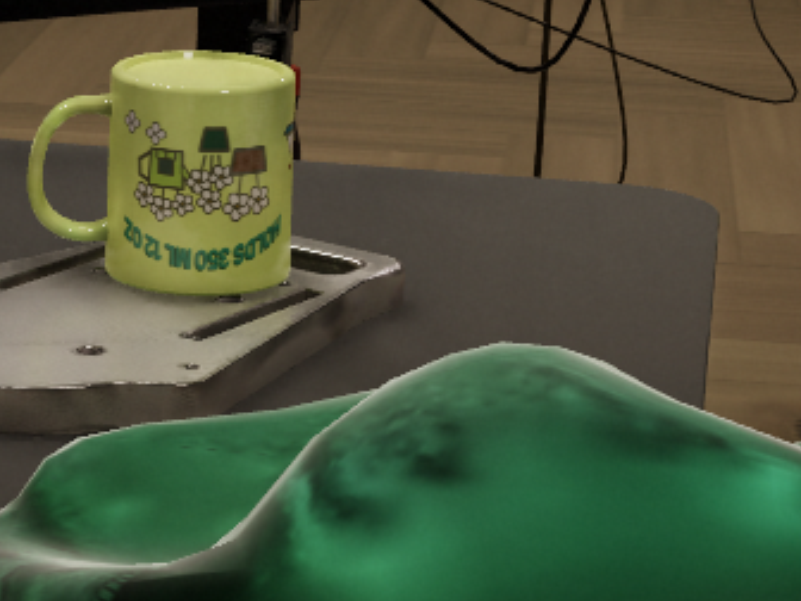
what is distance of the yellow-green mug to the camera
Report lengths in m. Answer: Depth: 1.34 m.
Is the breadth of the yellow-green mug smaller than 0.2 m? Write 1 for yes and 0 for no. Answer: 1
